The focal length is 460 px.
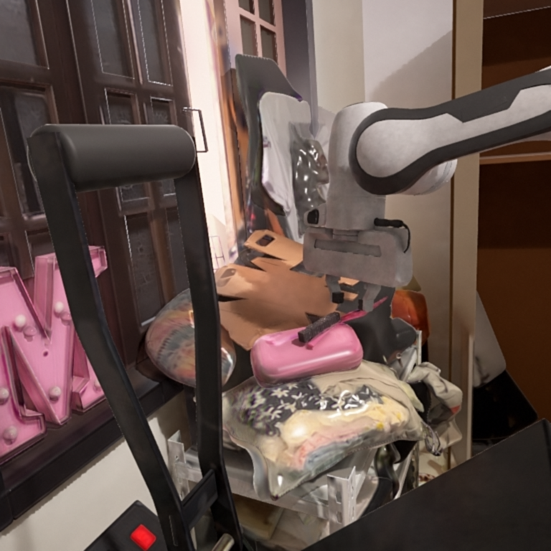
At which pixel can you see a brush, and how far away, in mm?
[310,331], 645 mm

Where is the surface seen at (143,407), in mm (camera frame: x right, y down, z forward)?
(-200, 201, 696)

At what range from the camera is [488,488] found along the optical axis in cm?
37.8

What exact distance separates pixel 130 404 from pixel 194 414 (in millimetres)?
518

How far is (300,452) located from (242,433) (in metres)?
0.10

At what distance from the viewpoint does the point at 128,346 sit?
0.79 m

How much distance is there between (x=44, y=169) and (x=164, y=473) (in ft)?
0.64

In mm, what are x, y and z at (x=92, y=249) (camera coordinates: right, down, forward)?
(-257, -37, 645)

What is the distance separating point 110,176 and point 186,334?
0.53 meters

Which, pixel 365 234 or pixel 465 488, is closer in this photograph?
pixel 465 488

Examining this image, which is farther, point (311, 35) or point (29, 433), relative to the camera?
point (311, 35)

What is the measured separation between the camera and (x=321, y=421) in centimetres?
57.7

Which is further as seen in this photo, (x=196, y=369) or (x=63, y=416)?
(x=63, y=416)

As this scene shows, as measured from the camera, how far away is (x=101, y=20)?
2.387ft

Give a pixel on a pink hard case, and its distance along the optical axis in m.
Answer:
[289, 364], 0.621 m

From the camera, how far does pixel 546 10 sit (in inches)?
62.10

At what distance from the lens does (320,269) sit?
29.03 inches

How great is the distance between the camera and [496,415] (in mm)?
1735

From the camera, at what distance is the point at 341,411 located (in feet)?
1.92
